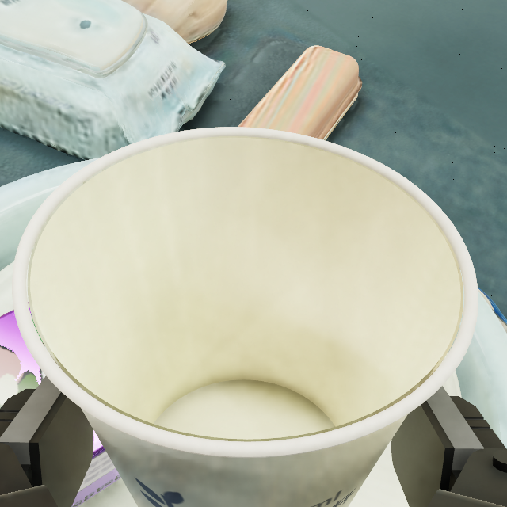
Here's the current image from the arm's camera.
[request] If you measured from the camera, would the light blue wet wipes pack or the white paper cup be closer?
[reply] The white paper cup.
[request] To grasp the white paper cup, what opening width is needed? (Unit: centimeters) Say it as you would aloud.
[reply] Seven centimetres.
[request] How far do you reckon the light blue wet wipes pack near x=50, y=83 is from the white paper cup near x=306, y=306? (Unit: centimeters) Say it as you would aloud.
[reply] Thirty-three centimetres.
